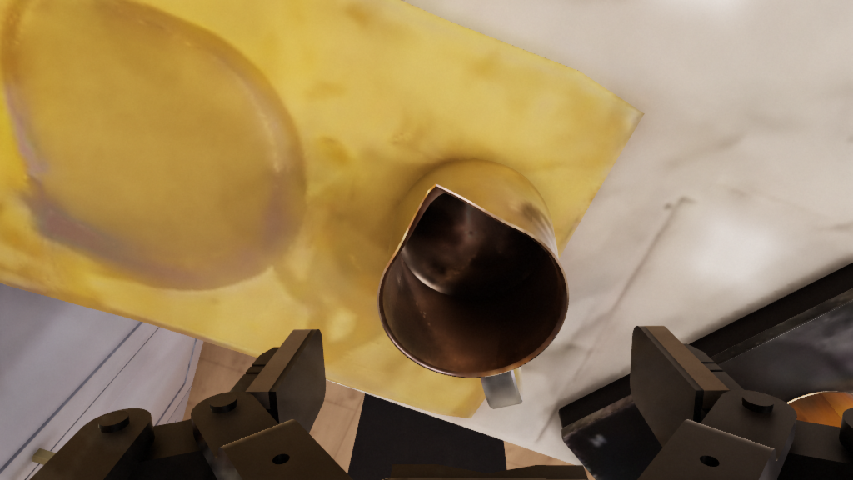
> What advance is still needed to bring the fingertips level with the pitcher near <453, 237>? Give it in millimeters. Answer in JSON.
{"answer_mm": 111}
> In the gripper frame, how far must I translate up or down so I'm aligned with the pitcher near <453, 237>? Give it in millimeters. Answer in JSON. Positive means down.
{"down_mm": -8}
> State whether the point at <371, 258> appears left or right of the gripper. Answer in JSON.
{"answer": "left"}
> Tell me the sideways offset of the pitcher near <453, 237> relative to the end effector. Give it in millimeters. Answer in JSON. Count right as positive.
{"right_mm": -6}
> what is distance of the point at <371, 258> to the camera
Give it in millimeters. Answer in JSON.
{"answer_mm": 268}
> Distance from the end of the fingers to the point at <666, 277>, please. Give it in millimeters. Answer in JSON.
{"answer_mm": 161}
